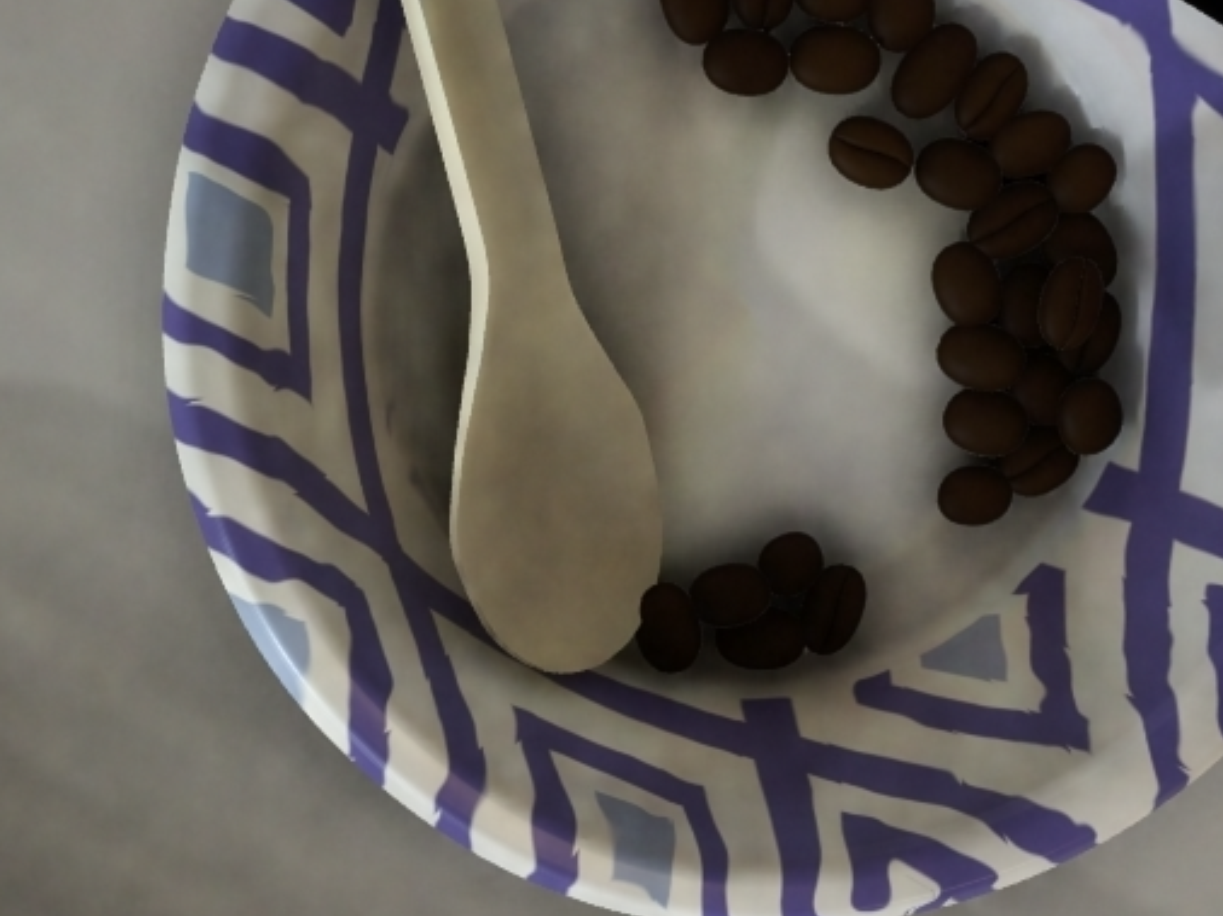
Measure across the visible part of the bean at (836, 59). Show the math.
True span ≈ 1.2 cm
Edges: (788, 59), (881, 59)
Span in pixels = 881 - 788 = 93 px
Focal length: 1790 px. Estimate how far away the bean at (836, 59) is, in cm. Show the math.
Depth = focal length · true span / span in pixels = 1790 · 1.2 / 93 = 23.1 cm
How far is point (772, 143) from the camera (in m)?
0.237
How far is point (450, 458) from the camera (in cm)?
24.4
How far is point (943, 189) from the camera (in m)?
0.233
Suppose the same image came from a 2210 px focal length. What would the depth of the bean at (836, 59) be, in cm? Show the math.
Depth = focal length · true span / span in pixels = 2210 · 1.2 / 93 = 28.5 cm
